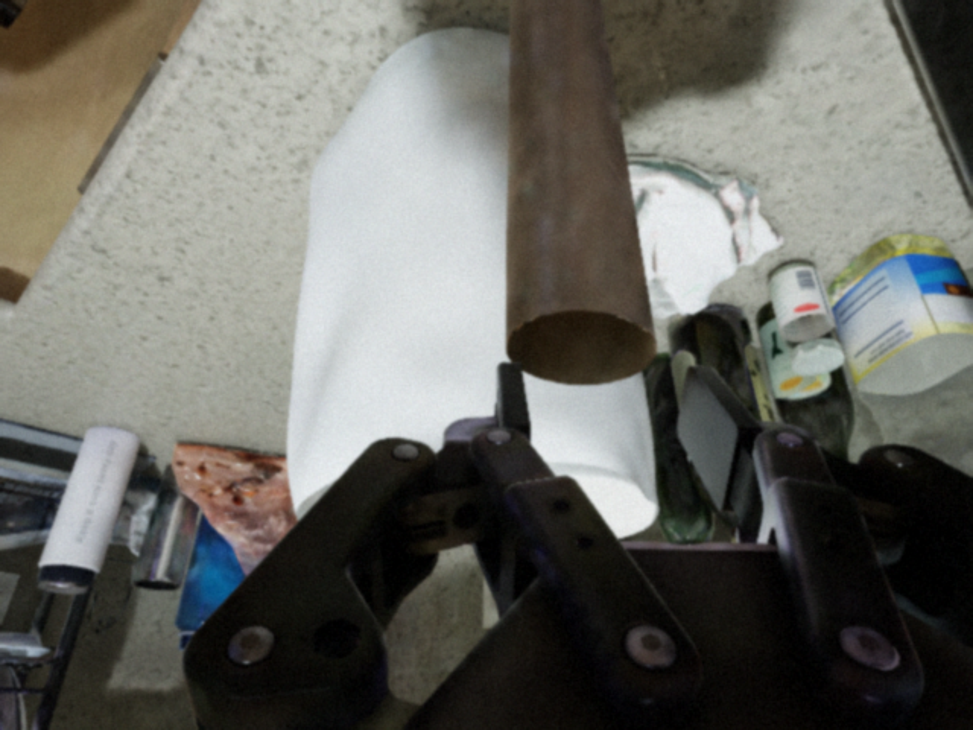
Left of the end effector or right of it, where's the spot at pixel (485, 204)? Left.
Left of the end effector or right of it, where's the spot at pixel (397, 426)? Left.
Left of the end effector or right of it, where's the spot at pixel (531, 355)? Left.
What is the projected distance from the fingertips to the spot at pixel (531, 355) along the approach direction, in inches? 1.6 in.
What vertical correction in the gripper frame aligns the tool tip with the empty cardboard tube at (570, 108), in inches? Up by 2.8 in.
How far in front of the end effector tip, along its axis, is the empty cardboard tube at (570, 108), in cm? 8.5 cm.
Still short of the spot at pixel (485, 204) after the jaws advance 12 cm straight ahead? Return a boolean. True
